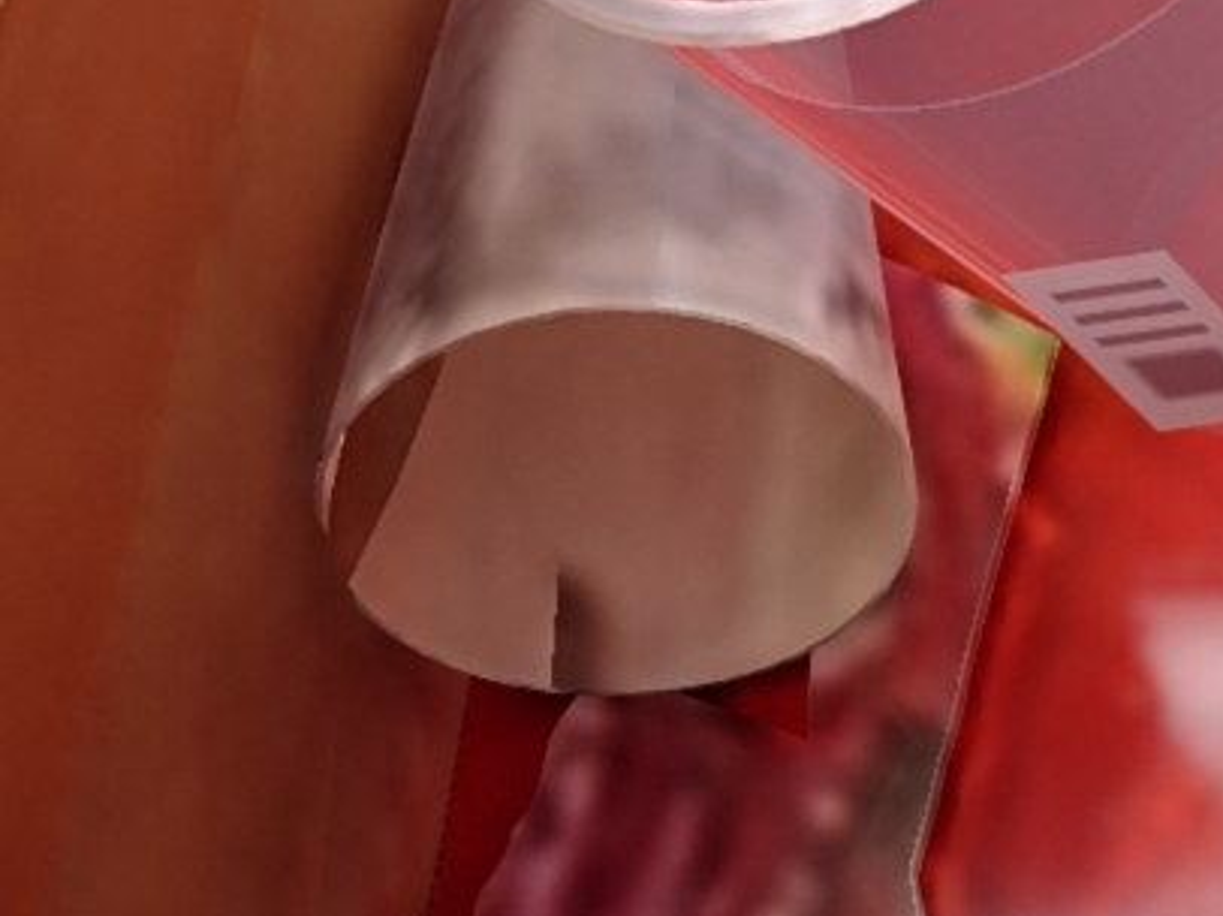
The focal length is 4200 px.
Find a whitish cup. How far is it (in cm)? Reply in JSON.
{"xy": [637, 441], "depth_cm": 53.5}
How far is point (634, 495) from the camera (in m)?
0.529
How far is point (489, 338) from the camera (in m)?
0.536
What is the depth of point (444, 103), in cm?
50.9
